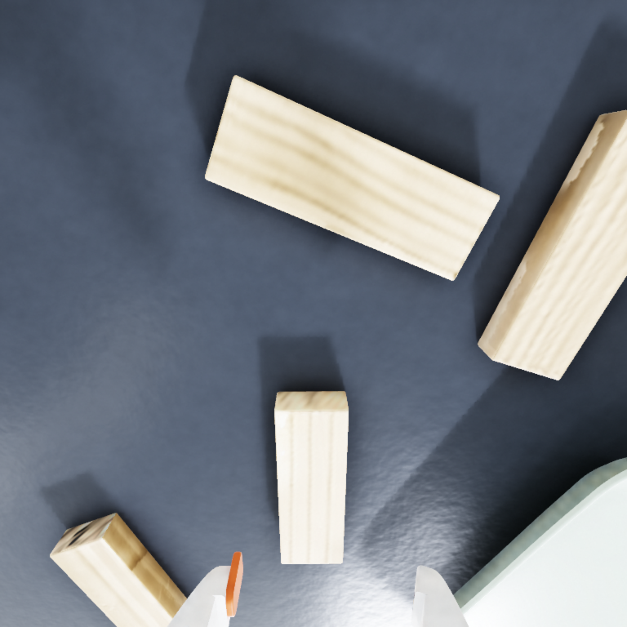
To grasp the spot at pixel [108, 605], the jaws have to slide left.
For the fingers to line up with the wooden block at [320, 414], the hand should shift 5 mm right.
The horizontal and vertical correction to target the spot at pixel [181, 215] is 31 mm left and 80 mm up.
For the jaws to point directly at the wooden block at [320, 414], the camera frame direction is up.
The wooden block at [320, 414] lies ahead of the gripper tips, along the gripper axis, by 26 mm.
Viewed through the wrist-mounted camera, the spot at pixel [302, 337] is displaced vertically from the gripper's boresight by 45 mm up.
